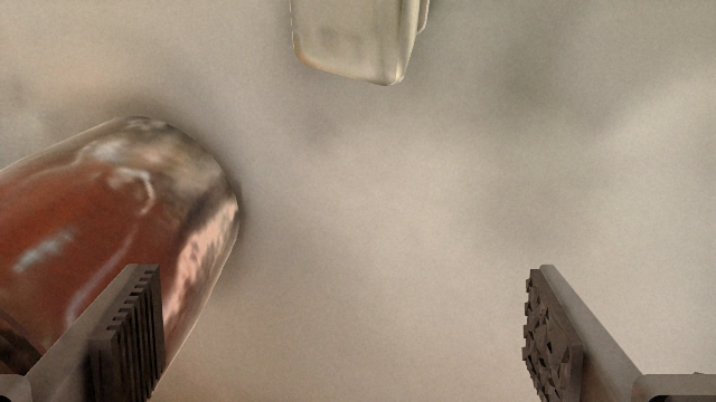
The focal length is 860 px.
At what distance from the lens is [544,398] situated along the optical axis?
16.8 cm

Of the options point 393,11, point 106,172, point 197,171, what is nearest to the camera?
point 393,11

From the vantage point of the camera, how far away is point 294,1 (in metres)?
0.211

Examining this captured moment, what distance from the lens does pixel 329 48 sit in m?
0.218

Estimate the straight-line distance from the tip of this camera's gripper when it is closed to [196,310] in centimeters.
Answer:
9.8

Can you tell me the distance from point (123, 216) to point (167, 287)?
2.5cm

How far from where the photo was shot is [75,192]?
0.246 m

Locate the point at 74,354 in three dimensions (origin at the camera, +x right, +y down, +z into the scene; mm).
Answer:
(-47, 26, 144)

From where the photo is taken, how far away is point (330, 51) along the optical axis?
21.8 centimetres

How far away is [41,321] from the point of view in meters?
0.211

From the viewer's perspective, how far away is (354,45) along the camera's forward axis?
215mm

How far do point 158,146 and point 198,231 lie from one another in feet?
0.106

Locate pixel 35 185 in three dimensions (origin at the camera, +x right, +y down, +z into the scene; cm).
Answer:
(-9.2, -0.4, 24.5)

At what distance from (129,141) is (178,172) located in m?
0.019

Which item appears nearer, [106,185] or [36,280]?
[36,280]

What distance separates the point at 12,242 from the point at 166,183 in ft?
0.191

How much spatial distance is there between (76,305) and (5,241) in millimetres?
25

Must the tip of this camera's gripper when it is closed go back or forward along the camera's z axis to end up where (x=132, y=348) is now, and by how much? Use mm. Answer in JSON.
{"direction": "back", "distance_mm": 24}

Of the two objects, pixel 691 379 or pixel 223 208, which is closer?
pixel 691 379

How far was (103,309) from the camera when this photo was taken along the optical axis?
0.162 m

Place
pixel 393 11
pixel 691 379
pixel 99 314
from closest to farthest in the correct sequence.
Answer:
1. pixel 691 379
2. pixel 99 314
3. pixel 393 11

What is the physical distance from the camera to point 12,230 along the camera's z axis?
0.226 meters

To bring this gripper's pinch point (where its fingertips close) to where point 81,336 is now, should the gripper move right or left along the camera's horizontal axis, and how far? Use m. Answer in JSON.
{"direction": "left", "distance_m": 0.045}

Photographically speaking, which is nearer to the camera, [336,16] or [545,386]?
[545,386]

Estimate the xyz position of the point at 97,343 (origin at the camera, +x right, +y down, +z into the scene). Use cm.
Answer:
(-4.5, 2.5, 14.9)

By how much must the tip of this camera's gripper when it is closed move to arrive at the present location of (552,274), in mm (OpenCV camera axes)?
(44, -10, -9)

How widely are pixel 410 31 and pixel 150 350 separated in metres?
0.098
